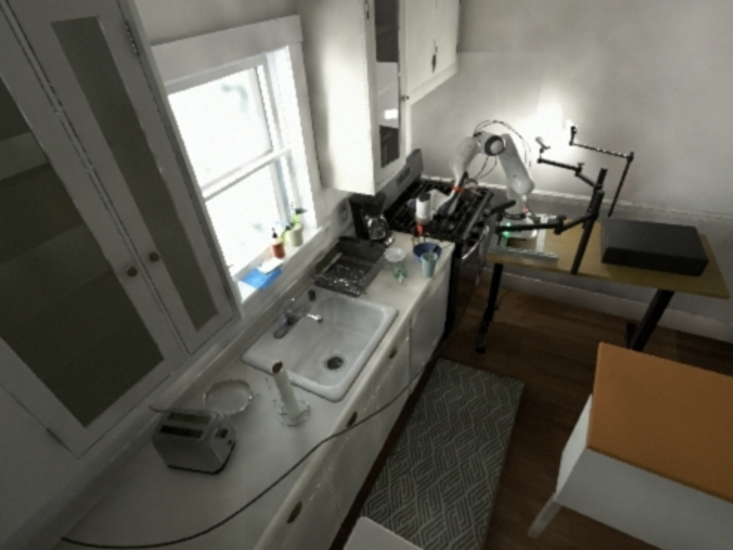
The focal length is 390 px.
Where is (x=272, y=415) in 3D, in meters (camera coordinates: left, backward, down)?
(0.387, -1.553, 0.577)

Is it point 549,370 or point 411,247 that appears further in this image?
point 549,370

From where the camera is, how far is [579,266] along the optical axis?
2.18 meters

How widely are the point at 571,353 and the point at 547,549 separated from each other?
4.546 ft

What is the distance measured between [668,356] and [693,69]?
71.09 inches

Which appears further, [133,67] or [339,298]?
[339,298]

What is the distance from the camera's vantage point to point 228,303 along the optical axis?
1.26m

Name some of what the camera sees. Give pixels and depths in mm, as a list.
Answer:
- glass cabinet door (391, 31): 1800 mm
- white paper towel roll (289, 397): 1458 mm
- round shallow container (237, 396): 1636 mm
- toaster (207, 430): 1311 mm

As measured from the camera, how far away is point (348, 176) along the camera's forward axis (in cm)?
205.3

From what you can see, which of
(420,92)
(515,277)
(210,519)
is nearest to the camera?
(210,519)

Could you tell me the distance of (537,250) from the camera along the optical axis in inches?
92.73

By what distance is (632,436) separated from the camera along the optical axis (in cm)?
141.7

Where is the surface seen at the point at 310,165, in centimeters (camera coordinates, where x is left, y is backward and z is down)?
(29.5, -200.6, -55.3)

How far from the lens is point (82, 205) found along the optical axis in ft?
2.63

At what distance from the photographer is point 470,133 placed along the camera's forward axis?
2.93m

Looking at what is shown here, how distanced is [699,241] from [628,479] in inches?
57.58

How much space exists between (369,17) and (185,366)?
4.967 feet

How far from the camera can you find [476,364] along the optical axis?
9.341 ft
